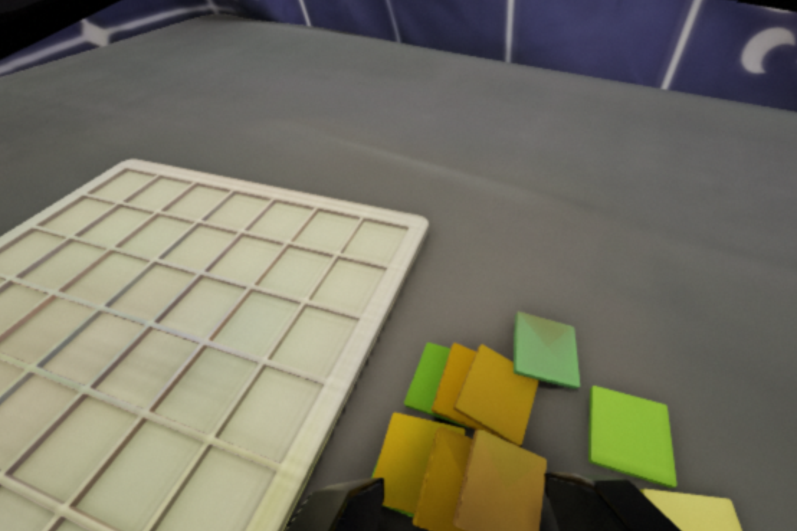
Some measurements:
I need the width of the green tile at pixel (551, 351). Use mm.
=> Looks like 27 mm.
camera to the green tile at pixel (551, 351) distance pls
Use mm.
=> Depth: 130 mm.
